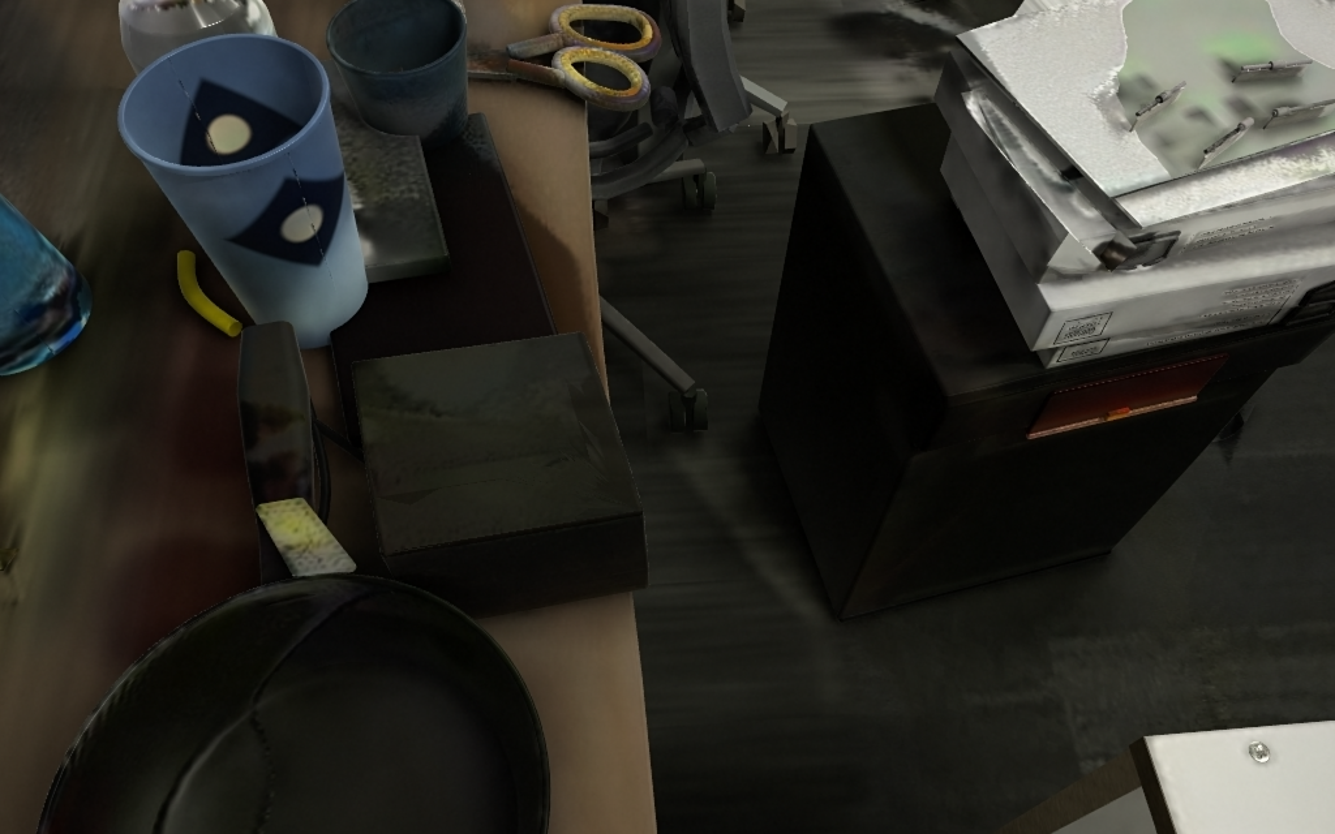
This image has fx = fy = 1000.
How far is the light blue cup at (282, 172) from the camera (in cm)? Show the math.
Physical size ≈ 7.8 cm
Endpoints: (195, 236), (336, 134)
Size in pixels = √((336 - 195)² + (236 - 134)²) = 174 px
Depth = focal length · physical size / size in pixels = 1000 · 7.8 / 174 = 44.8 cm
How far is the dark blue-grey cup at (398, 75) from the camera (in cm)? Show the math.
Physical size ≈ 6.8 cm
Endpoints: (341, 75), (468, 75)
Size in pixels = 468 - 341 = 127 px
Depth = focal length · physical size / size in pixels = 1000 · 6.8 / 127 = 53.5 cm
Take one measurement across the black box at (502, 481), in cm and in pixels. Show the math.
Physical size ≈ 11.7 cm
Endpoints: (480, 345), (524, 611)
Size in pixels = √((524 - 480)² + (611 - 345)²) = 270 px
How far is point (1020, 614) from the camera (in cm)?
126.5
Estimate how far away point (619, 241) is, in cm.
158.4
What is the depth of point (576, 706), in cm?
42.3
